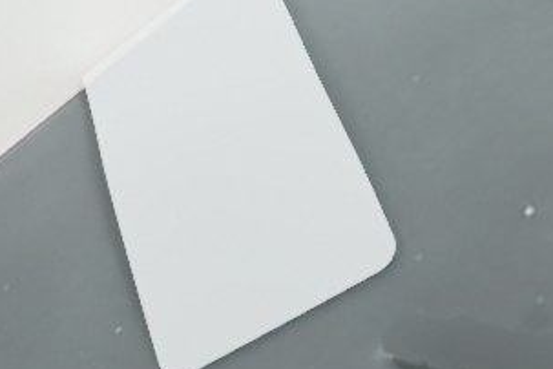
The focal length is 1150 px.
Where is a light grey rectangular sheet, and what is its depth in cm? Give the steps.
Position in the image: (256, 172)
Edge pixels: (117, 216), (335, 111)
Size in pixels = √((335 - 117)² + (216 - 111)²) = 242 px
Real size ≈ 7.3 cm
Depth = focal length · real size / size in pixels = 1150 · 7.3 / 242 = 34.7 cm
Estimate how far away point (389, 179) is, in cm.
31.8
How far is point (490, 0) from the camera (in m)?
0.343
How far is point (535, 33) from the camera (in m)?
0.328
